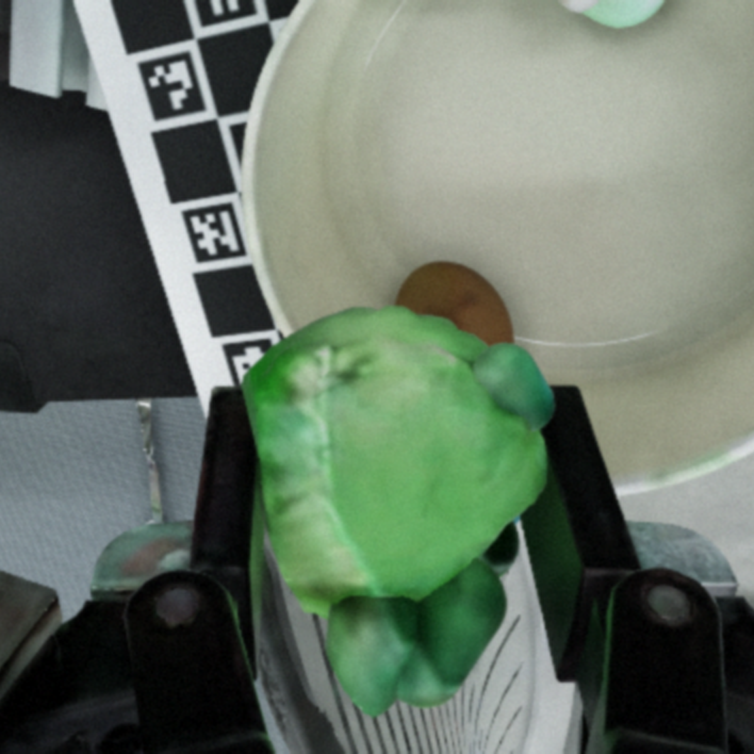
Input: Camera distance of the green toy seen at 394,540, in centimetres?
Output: 13.8
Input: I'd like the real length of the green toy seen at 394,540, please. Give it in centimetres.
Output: 5.6
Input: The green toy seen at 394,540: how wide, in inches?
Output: 1.5
